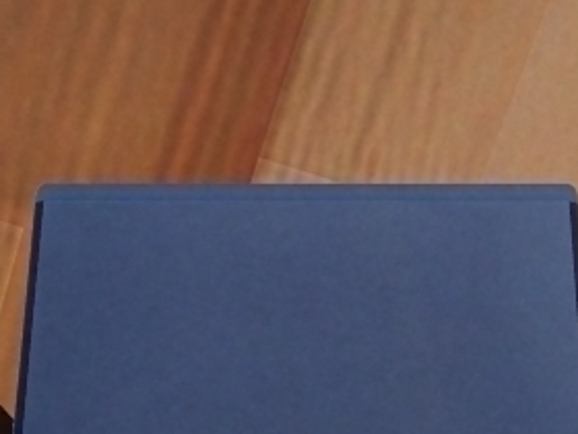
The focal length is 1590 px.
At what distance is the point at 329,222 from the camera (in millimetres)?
85

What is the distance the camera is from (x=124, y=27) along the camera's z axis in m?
0.226

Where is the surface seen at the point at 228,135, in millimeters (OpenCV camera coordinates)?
(-9, -12, 231)

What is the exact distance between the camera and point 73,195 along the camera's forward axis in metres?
0.086

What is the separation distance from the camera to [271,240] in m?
0.085

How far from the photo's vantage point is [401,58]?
22.6cm

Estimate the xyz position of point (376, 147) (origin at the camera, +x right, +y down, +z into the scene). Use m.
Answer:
(0.013, -0.010, 0.231)

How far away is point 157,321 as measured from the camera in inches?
3.25

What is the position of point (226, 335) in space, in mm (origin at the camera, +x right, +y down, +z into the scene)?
(-3, 6, 82)

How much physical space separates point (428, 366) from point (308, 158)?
152mm

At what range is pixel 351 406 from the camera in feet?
0.263

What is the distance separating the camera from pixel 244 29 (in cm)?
22.6

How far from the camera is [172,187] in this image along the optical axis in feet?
0.283
